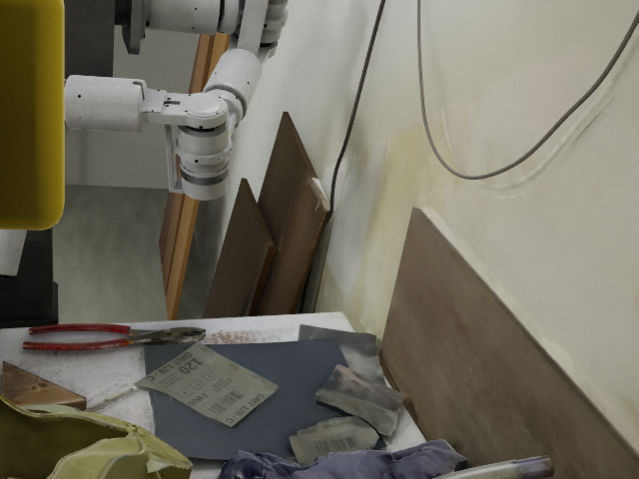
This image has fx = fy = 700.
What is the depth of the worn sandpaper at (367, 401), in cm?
100.5
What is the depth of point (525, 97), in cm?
76.7
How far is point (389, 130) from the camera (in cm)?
113.1
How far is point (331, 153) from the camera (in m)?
1.418
